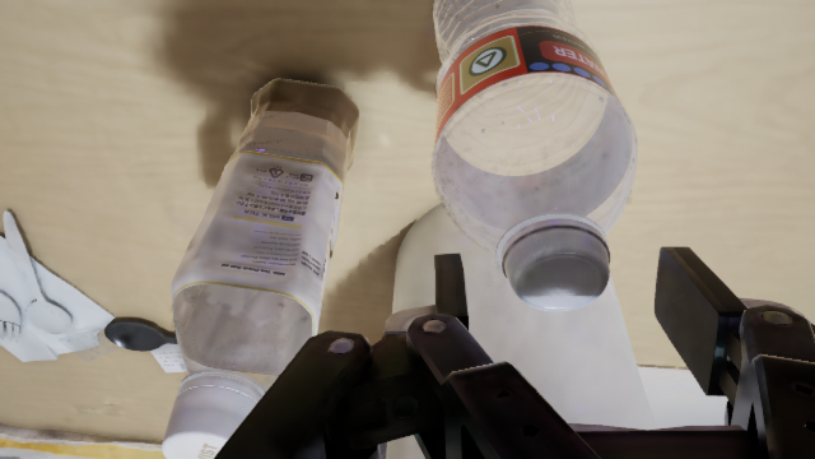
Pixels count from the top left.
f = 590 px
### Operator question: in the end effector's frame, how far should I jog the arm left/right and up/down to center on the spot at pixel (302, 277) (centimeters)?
left 8.6 cm; down 2.8 cm

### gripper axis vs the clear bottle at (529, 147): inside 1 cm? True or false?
false

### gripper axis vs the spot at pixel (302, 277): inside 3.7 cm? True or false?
false

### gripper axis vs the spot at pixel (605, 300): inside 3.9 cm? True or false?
false

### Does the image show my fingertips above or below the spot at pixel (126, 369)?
above

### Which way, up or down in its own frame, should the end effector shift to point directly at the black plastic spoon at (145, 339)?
down

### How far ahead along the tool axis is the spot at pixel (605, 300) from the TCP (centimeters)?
13.4 cm

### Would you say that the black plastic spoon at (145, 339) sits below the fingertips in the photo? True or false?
true

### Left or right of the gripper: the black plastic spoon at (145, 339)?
left

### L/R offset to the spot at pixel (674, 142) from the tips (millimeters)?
right 112 mm

